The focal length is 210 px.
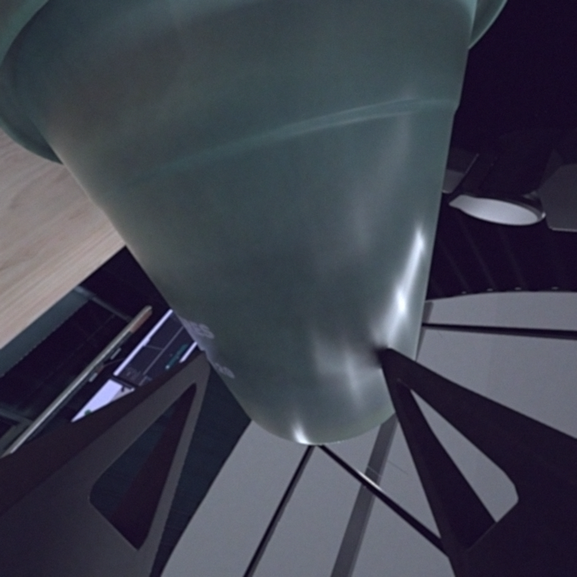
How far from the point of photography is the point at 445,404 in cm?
6.4

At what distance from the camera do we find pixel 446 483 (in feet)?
0.23

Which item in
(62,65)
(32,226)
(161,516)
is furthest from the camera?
(32,226)

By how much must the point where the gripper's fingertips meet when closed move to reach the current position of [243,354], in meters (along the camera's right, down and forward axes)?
(-0.025, -0.005, -0.009)

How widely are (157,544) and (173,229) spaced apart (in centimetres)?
10.5

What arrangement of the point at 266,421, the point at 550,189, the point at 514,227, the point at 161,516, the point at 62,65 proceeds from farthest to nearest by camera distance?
the point at 514,227 → the point at 550,189 → the point at 266,421 → the point at 161,516 → the point at 62,65

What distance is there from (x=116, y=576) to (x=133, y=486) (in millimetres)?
22

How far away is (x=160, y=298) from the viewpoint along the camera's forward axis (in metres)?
1.61

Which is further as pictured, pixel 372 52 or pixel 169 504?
pixel 169 504

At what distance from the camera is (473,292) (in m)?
1.44

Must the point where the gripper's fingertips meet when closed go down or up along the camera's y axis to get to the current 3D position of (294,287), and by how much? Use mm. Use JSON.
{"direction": "up", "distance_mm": 36}

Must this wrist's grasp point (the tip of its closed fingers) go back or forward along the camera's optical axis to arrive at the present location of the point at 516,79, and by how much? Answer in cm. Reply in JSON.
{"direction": "forward", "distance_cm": 57.7}

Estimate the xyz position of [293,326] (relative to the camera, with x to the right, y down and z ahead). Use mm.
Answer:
(2, 15, 83)

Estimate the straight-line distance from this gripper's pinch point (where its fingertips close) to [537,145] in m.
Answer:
0.47

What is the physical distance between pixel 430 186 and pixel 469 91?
1164 millimetres

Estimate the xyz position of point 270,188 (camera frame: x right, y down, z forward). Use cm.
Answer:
(-0.5, -2.8, 5.8)

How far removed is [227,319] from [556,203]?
18.16 inches

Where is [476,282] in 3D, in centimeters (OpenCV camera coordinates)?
(125.8, -4.0, 138.3)

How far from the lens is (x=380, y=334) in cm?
9.6

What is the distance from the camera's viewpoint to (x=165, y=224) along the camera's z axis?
0.222 feet

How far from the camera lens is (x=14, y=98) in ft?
0.22

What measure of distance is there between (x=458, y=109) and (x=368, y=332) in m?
1.20

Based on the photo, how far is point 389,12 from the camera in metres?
0.05

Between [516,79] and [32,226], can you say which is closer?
[32,226]

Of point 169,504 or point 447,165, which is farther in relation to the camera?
point 447,165

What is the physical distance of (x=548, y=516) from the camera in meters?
0.04

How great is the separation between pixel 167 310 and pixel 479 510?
6.499ft
